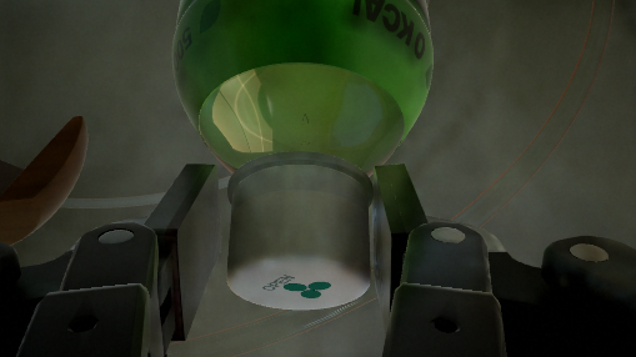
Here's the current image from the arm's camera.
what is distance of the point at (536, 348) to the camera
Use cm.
8.6 centimeters
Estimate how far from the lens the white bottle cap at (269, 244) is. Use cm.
11.2 centimeters
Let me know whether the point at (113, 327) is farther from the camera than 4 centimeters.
Yes
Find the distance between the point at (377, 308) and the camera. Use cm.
17.8 centimeters
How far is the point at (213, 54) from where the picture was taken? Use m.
0.128 meters
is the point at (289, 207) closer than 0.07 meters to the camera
No
